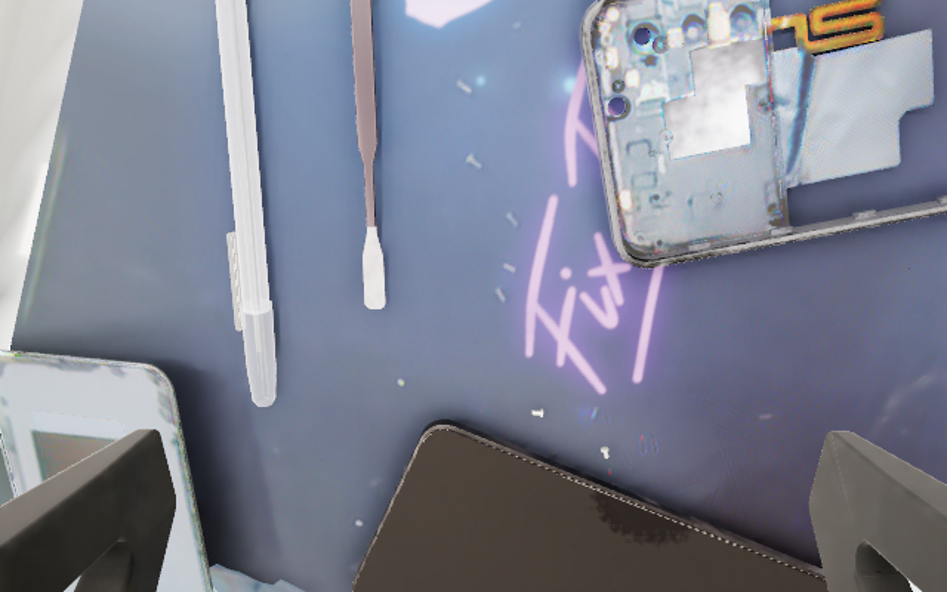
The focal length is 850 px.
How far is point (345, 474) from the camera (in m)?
0.277
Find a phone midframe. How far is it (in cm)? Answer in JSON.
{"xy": [700, 88], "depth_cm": 23.0}
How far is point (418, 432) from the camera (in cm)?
27.1
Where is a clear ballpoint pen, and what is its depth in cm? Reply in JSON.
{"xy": [237, 98], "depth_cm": 22.9}
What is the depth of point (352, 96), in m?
0.237
